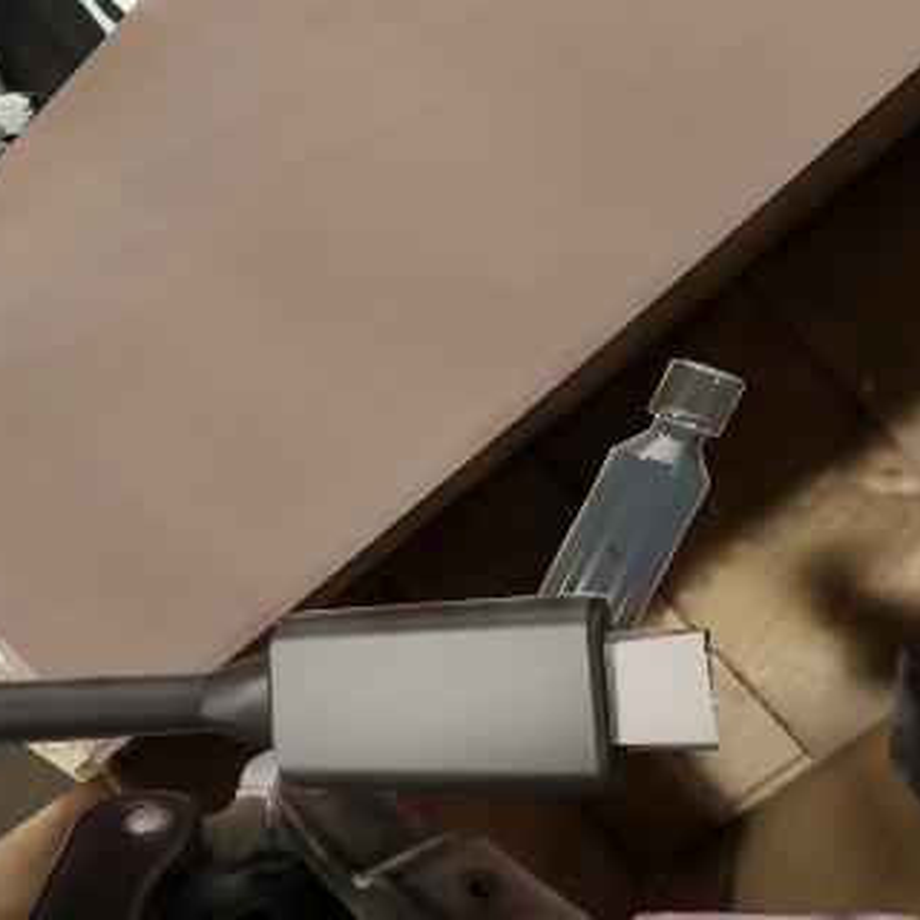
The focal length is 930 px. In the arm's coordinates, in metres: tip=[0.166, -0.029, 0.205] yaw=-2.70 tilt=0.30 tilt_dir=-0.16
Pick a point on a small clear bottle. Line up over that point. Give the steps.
Small clear bottle: pixel (648, 478)
Going straight down, the gripper lands at: (651, 537)
Offset right in the picture: about -0.002 m
Offset up in the picture: about 0.020 m
Picture right, in the arm's axes = (cos(yaw), sin(yaw)) = (cos(-2.70), sin(-2.70)) = (-0.904, -0.427)
Picture up, in the arm's axes = (-sin(yaw), cos(yaw)) = (0.427, -0.904)
Move = offset right * picture right + offset up * picture up = -0.002 * (-0.904, -0.427) + 0.020 * (0.427, -0.904) = (0.010, -0.017) m
Target = tip + move = (0.166, -0.029) + (0.010, -0.017) = (0.176, -0.046) m
Distance to move = sqrt(0.010^2 + (-0.017)^2) = 0.01972 m
Already lined up (within 0.02 m)? 0.01972 < 0.02, so yes
